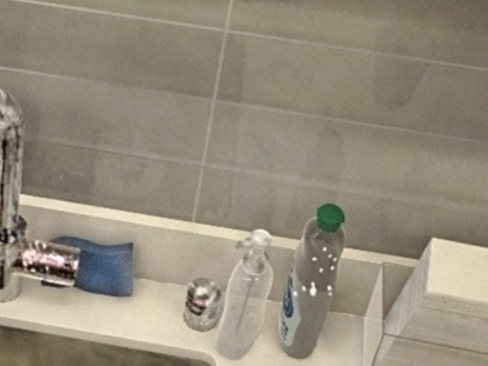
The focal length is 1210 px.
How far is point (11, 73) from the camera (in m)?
1.39
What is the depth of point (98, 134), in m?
1.43
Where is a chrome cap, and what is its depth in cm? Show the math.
Location: (203, 308)
Edge pixels: (198, 331), (206, 277)
Size in pixels = sqrt((206 - 198)^2 + (331 - 277)^2) = 55 px
Physical size: about 6.8 cm
Depth = focal length * physical size / size in pixels = 1210 * 6.8 / 55 = 149.6 cm
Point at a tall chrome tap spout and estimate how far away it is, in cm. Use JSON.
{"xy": [8, 140], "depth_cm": 135.0}
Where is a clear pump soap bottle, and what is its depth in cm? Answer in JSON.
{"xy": [249, 315], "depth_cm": 141.2}
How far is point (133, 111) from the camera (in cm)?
139.5
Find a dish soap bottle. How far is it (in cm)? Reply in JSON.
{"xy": [311, 280], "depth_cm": 137.4}
